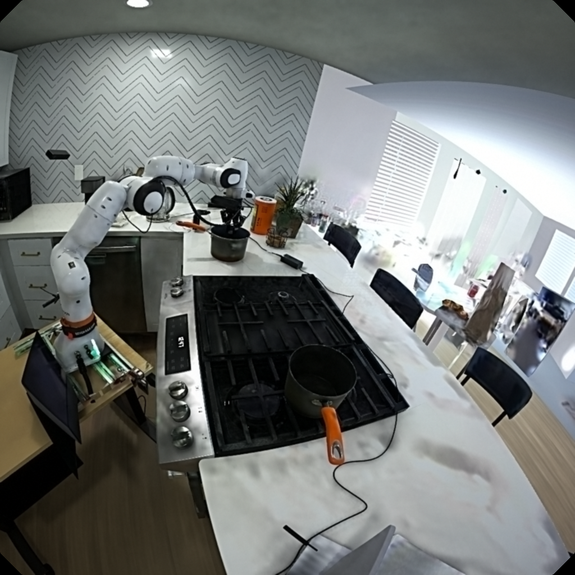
Q: From where this photo was taken, how far away is the orange canister at (264, 223)?
A) 0.863 metres
B) 1.618 metres
A: B
Q: Distance between the stovetop grate at (261, 442) and the bar stool at (484, 374) please
A) 0.471 metres
B) 2.200 metres
C) 1.018 metres
A: C
Q: Give me the range from the camera to the bar stool at (484, 374).
A) 0.538 metres
B) 0.937 metres
C) 1.632 metres
A: B
